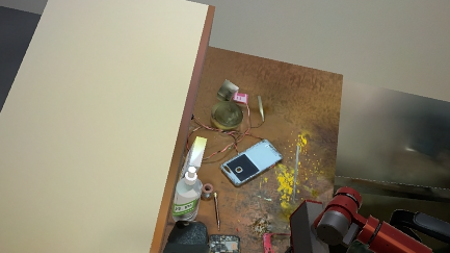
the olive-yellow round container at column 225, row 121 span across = 0.08 meters
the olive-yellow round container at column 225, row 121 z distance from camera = 2.07 meters
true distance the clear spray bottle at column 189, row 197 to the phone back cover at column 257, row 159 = 0.29 meters
